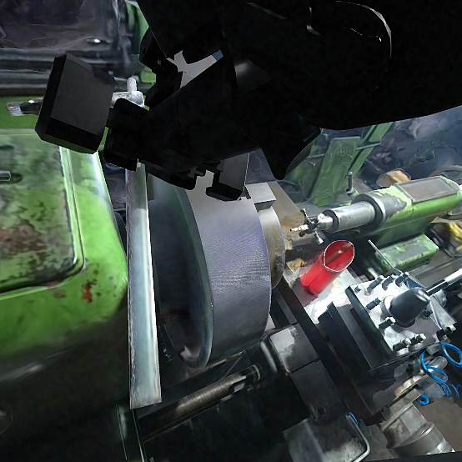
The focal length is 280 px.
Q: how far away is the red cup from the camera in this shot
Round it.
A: ~72 centimetres
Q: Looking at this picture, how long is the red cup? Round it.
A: ~16 centimetres
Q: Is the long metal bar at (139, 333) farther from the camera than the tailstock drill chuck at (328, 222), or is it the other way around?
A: the tailstock drill chuck
